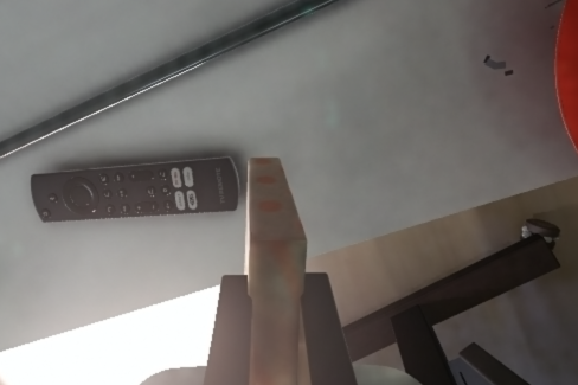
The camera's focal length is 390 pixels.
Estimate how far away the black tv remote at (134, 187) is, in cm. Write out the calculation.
Actual size ~ 3.8 cm
Opposite edges: (133, 164), (137, 216)
Size in the image = sqrt((137 - 133)**2 + (216 - 164)**2) = 52 px
Distance from the camera = focal length * actual size / size in the image = 390 * 3.8 / 52 = 28.5 cm
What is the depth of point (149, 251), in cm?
30.4
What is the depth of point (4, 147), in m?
0.291
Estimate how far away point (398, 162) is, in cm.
25.8
